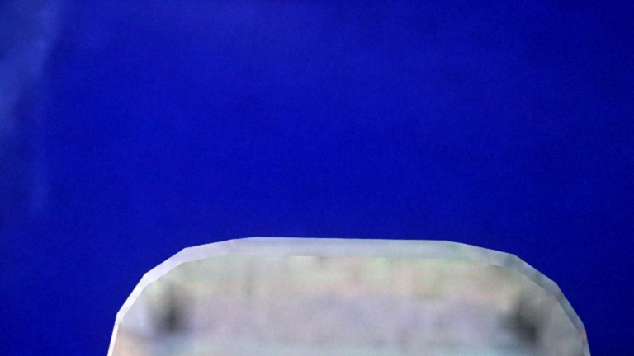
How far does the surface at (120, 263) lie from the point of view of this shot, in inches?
7.4 inches or so.
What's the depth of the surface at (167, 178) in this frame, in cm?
About 19.0 centimeters from the camera.
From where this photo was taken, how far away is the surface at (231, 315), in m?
Somewhere near 0.082 meters.
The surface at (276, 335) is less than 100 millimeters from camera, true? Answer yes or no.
Yes.
